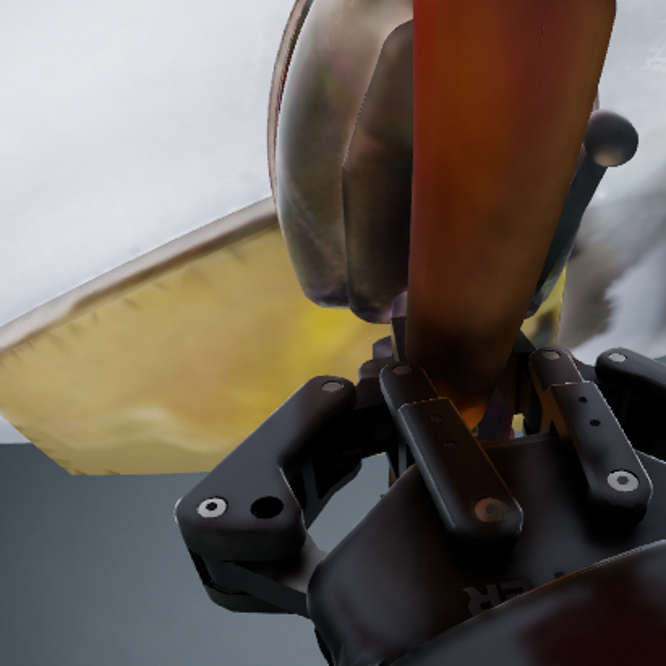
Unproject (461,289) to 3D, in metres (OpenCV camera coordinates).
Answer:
(0.025, -0.008, 0.093)

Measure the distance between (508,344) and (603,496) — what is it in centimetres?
5.0

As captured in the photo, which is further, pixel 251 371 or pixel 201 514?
pixel 251 371

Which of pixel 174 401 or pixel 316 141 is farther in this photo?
pixel 174 401

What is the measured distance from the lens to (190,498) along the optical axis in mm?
85

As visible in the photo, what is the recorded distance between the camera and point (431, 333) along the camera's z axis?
0.363 feet

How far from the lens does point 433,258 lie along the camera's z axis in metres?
0.09

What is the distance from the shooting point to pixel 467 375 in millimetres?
119

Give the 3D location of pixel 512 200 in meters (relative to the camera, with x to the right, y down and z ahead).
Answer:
(0.029, -0.021, 0.072)

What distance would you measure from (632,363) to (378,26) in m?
0.11

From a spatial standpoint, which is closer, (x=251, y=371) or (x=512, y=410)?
(x=512, y=410)

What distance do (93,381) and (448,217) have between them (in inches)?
15.15

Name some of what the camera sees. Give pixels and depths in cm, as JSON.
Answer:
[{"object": "clothes iron", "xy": [394, 81], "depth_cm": 11.5}]

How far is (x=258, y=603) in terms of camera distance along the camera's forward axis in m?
0.09

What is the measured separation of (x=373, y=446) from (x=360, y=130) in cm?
8.8

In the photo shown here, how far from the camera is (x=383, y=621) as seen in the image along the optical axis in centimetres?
6.1

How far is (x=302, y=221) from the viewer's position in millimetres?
176

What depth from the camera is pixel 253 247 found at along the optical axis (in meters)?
0.28
